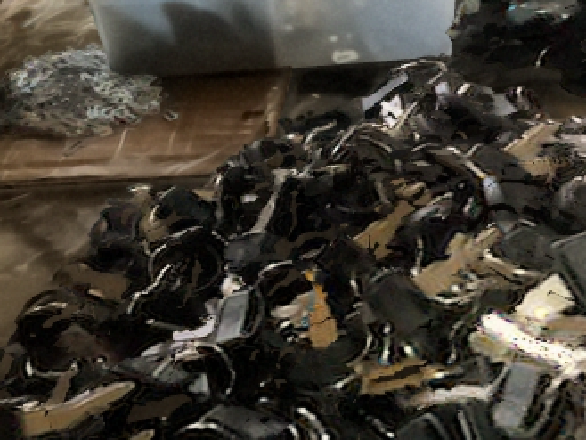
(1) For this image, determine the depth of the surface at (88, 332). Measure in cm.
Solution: 29 cm
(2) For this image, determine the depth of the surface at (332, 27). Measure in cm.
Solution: 42 cm
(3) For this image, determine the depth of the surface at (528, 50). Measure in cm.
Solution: 40 cm
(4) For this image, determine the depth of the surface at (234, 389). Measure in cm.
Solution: 26 cm
